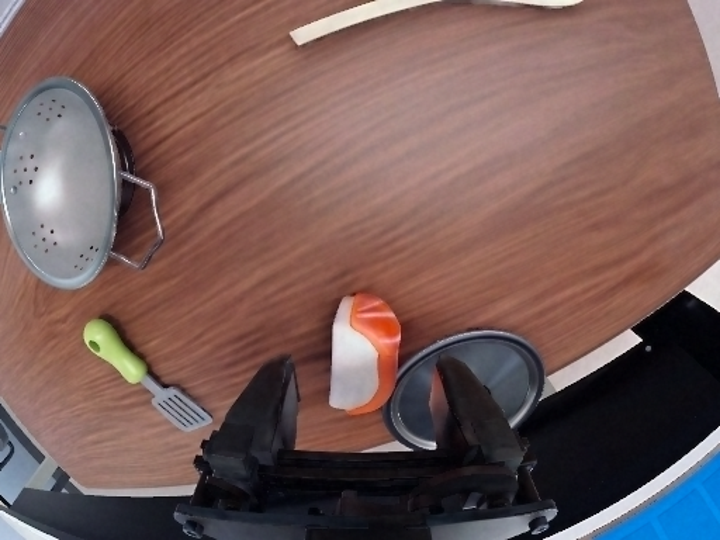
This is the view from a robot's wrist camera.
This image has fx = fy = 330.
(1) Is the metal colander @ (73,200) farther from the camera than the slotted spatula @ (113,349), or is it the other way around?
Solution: The slotted spatula.
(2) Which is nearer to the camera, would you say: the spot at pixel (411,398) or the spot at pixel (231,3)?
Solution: The spot at pixel (231,3).
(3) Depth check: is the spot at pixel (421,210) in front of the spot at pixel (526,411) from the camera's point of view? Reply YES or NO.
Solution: YES.
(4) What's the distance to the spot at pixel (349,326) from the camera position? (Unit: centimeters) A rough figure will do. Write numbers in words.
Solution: Thirteen centimetres.
